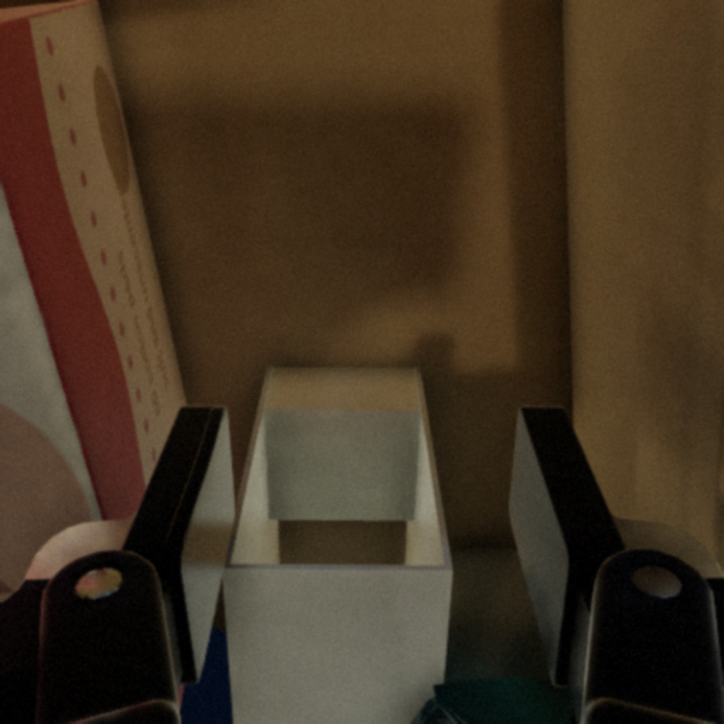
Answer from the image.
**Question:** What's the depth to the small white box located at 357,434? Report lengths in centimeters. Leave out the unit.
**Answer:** 17.9

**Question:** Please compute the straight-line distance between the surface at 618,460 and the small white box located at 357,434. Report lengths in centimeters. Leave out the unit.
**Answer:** 5.5

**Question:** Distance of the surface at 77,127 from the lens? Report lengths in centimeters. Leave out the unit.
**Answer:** 13.8

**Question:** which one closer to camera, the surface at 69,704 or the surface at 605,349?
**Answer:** surface at 69,704

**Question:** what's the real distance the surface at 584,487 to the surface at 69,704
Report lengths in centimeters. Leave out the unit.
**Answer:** 6.7

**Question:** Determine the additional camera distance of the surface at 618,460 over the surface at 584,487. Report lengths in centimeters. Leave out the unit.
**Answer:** 5.7

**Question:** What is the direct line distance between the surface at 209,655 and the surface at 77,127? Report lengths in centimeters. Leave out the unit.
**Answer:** 11.8

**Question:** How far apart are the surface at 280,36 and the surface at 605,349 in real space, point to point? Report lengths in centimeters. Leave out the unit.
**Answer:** 9.0

